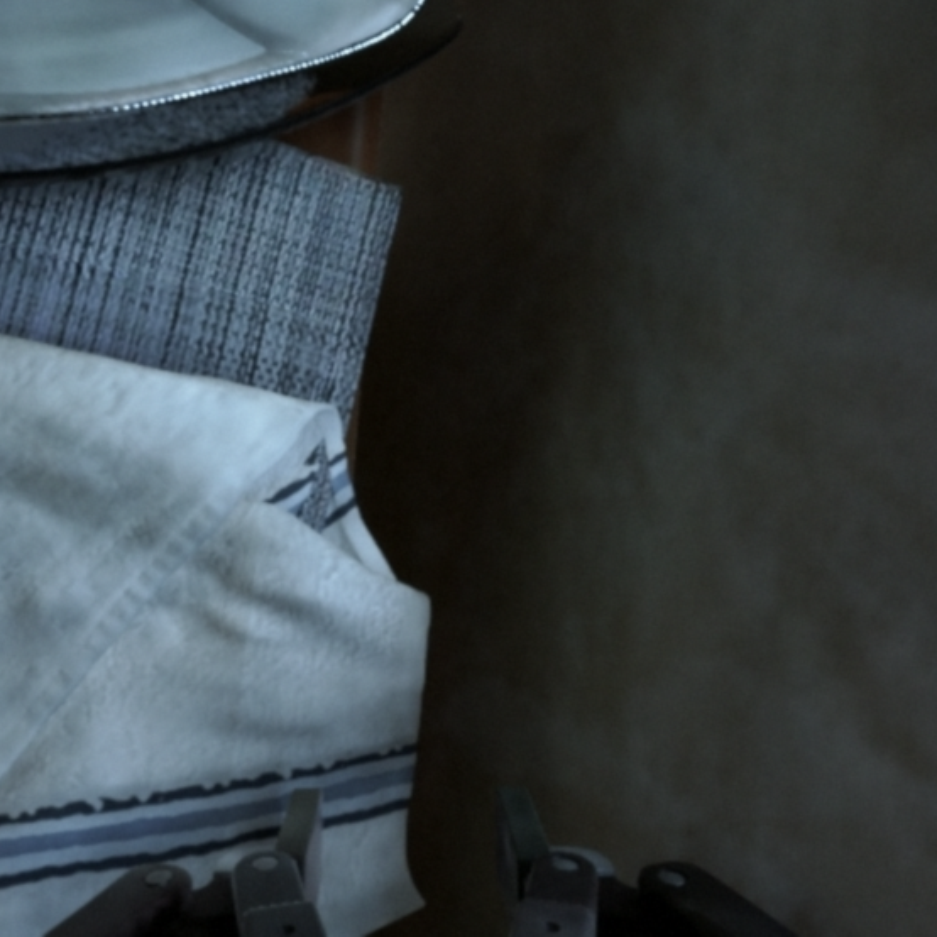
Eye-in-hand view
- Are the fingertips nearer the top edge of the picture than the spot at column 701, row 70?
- No.
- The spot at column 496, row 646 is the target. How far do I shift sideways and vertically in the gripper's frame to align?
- Right by 1.4 in / up by 0.8 in.
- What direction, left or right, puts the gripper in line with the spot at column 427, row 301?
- Right.
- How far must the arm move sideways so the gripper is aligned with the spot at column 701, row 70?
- Right by 3.2 in.
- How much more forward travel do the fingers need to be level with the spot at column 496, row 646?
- About 4.0 in.
